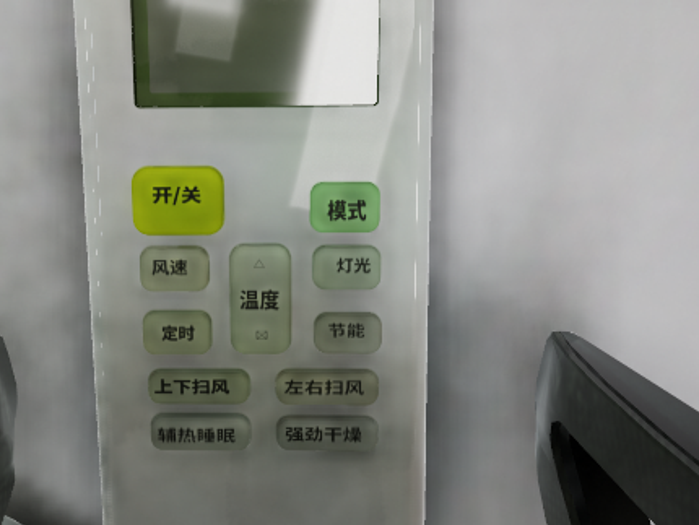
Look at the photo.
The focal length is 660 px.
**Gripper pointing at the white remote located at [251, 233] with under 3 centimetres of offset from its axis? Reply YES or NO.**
YES

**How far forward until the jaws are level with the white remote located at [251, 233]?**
1.5 centimetres

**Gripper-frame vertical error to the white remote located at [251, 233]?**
up: 1.4 centimetres

